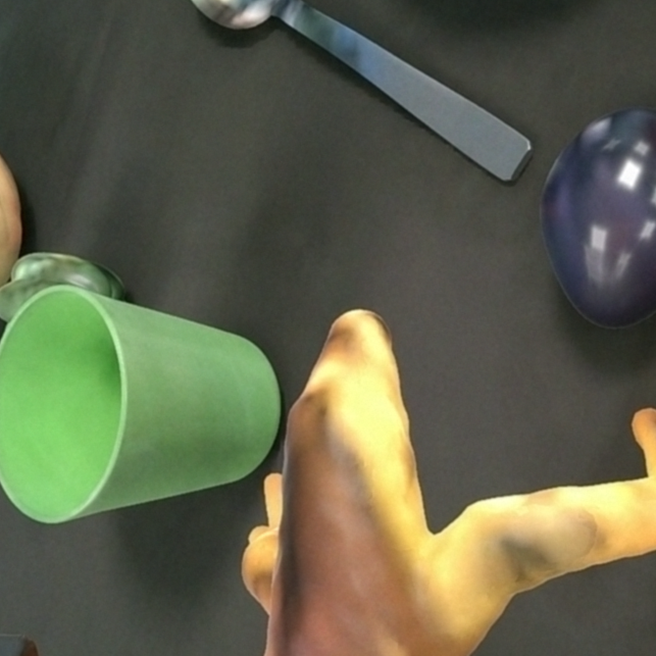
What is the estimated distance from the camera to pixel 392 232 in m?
0.317

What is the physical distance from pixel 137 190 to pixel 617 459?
0.245 metres

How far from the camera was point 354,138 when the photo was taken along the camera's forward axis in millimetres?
331

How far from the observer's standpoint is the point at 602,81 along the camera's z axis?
0.272m

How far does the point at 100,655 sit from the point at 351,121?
9.77 inches

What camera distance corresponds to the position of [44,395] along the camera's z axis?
329 mm

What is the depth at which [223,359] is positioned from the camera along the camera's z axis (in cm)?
31.5

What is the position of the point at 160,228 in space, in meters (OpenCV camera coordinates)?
(-0.072, -0.043, 0.396)

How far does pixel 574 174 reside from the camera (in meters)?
0.227

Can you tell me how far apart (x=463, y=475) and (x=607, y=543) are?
0.166 meters

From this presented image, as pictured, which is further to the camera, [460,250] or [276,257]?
[276,257]

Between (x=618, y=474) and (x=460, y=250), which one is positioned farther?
(x=460, y=250)

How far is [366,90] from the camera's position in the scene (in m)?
0.330

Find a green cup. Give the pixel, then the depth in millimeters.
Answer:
(94, 402), 343 millimeters

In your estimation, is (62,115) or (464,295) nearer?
(464,295)

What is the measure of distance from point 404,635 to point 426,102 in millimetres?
215

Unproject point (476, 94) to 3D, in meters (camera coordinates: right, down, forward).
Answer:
(0.049, -0.077, 0.300)

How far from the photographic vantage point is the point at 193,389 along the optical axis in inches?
11.62
